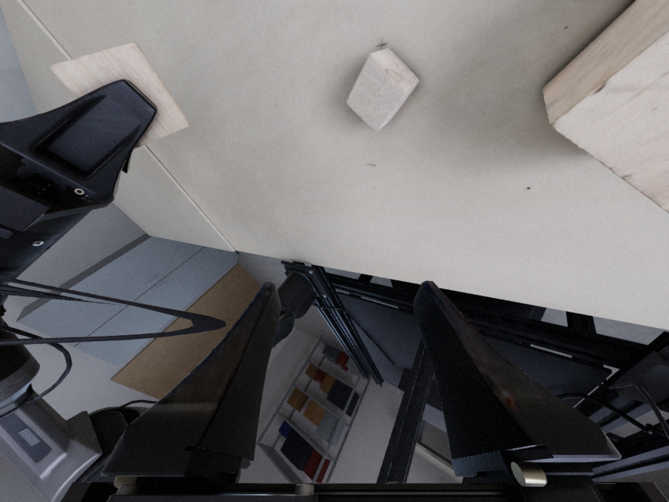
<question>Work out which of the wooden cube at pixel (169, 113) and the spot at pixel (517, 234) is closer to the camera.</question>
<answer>the wooden cube at pixel (169, 113)</answer>
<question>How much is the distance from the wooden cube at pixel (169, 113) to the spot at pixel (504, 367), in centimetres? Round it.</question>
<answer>25 cm</answer>
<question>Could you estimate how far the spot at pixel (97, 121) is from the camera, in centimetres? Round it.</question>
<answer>13 cm</answer>
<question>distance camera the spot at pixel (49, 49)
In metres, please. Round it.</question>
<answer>0.45 m</answer>
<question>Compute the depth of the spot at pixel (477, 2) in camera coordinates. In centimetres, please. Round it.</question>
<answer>14 cm</answer>
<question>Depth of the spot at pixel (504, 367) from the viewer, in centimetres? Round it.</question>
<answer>7 cm</answer>
